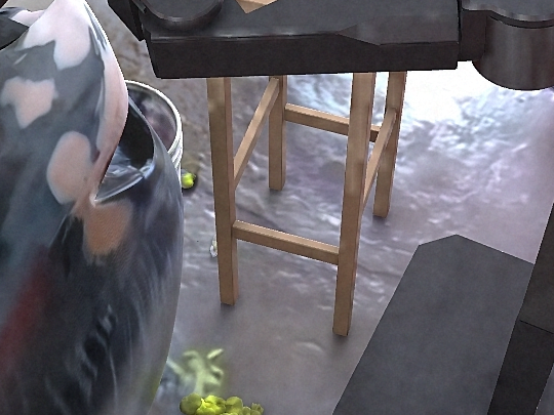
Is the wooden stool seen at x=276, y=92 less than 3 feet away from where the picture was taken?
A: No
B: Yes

A

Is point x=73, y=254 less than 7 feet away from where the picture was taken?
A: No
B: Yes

B

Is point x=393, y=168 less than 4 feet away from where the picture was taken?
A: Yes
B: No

B

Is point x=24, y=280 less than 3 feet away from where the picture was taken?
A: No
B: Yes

A

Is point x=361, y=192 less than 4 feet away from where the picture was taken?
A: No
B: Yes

A

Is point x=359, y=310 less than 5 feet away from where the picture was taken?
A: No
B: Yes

A

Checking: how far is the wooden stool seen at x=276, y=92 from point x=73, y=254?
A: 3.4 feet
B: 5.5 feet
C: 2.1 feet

A

